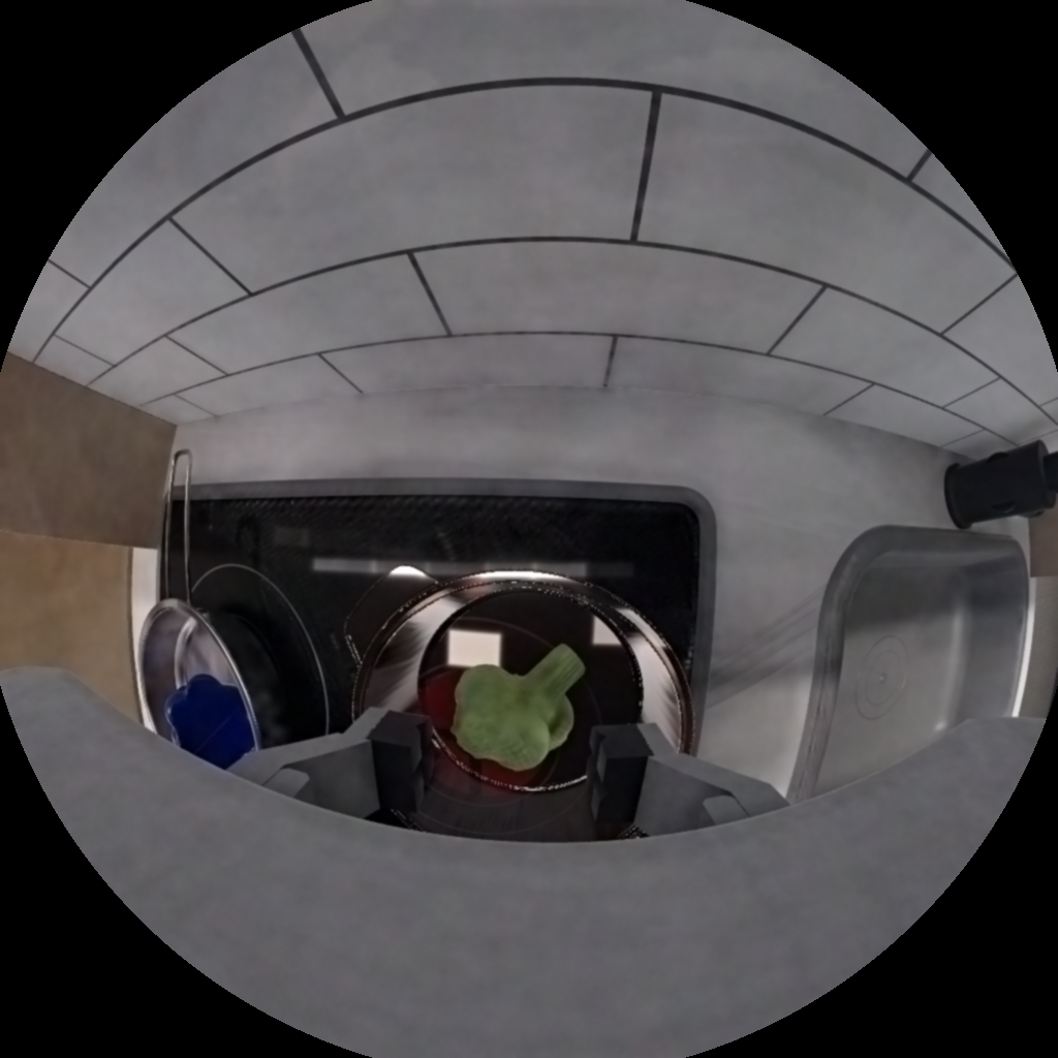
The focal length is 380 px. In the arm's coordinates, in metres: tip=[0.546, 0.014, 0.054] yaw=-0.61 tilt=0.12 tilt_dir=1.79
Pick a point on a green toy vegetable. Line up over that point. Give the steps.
Green toy vegetable: pixel (529, 730)
Going straight down, the gripper lands at: (514, 735)
Gap right in the image ≈ 0.003 m
Gap up in the image ≈ 0.001 m
Image right, in the arm's axes = (cos(yaw), sin(yaw)) = (cos(-0.61), sin(-0.61)) = (0.820, -0.573)
Image up, in the arm's axes = (-sin(yaw), cos(yaw)) = (0.573, 0.820)
Move = gap right · image right + gap up · image up = 0.003 · (0.820, -0.573) + 0.001 · (0.573, 0.820) = (0.003, -0.001) m
Goal = tip + move = (0.546, 0.014) + (0.003, -0.001) = (0.549, 0.013) m
Length of the move = √(0.003² + (-0.001)²) = 0.003 m
Lined up before the move (within 0.02 m)? 0.003 < 0.02, so yes
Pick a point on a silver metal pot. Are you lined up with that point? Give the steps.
Silver metal pot: pixel (173, 632)
Going straight down, the gripper lands at: (514, 735)
Gap right in the image ≈ -0.175 m
Gap up in the image ≈ -0.004 m
Image right, in the arm's axes = (cos(yaw), sin(yaw)) = (cos(-0.61), sin(-0.61)) = (0.820, -0.573)
Image up, in the arm's axes = (-sin(yaw), cos(yaw)) = (0.573, 0.820)
Move = gap right · image right + gap up · image up = -0.175 · (0.820, -0.573) + (-0.004) · (0.573, 0.820) = (-0.146, 0.097) m
Goal = tip + move = (0.546, 0.014) + (-0.146, 0.097) = (0.400, 0.111) m
Length of the move = √((-0.146)² + 0.097²) = 0.175 m
Lined up (within 0.02 m)? 0.175 ≥ 0.02, so no
